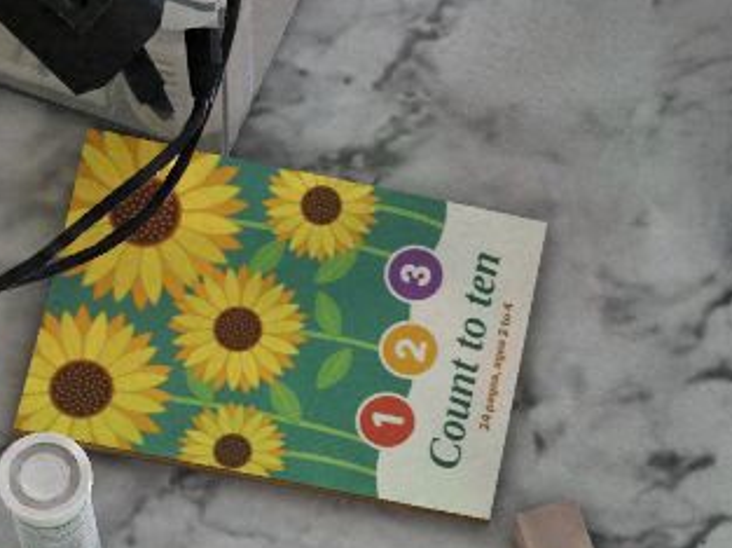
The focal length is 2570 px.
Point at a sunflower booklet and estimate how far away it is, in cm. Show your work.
Location: (300, 333)
Endpoints: (250, 480), (310, 173)
Size in the image = √((310 − 250)² + (480 − 173)²) = 313 px
True size ≈ 13.0 cm
Depth = focal length × true size ÷ size in the image = 2570 × 13.0 ÷ 313 = 106.7 cm
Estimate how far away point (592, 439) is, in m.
1.03
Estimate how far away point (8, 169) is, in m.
1.06
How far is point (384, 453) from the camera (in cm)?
101.2
